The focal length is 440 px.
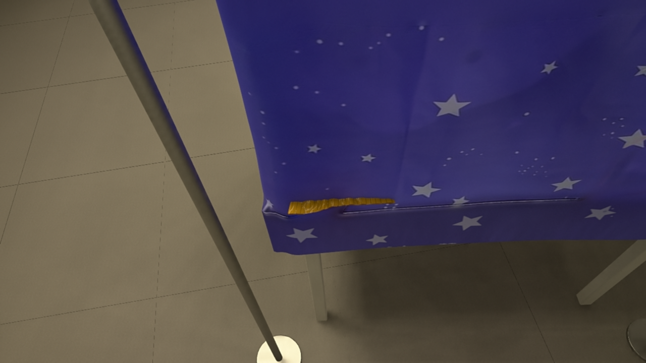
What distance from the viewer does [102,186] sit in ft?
5.822

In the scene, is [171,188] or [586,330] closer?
[586,330]

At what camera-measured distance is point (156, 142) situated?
190.2 cm

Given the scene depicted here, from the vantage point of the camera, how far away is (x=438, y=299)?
1.435 metres

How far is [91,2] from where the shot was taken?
368 millimetres

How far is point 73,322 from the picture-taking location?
1448 mm

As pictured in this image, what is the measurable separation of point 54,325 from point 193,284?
1.514 ft

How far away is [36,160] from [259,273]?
45.07 inches

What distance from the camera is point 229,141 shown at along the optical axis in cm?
188.5

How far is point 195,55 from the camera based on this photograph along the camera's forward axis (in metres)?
2.243

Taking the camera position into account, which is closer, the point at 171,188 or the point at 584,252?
the point at 584,252

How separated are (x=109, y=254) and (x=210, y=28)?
1350 mm

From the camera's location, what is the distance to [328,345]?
4.485ft

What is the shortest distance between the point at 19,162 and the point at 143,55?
78.1 cm

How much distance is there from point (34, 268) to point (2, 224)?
0.916 feet

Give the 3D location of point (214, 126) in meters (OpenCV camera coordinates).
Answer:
(-0.480, -0.245, 1.942)

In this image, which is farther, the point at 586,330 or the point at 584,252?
the point at 584,252

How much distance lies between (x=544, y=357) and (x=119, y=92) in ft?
6.755

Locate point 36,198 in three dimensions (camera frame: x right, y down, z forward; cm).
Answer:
(-114.7, 6.8, 175.4)

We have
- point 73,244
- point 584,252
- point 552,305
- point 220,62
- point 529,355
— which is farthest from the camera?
point 220,62

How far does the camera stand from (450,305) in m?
1.422

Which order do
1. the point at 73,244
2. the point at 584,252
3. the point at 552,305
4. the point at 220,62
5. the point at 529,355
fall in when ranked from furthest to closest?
the point at 220,62, the point at 73,244, the point at 584,252, the point at 552,305, the point at 529,355

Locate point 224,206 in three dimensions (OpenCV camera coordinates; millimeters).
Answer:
(-381, 96, 1690)
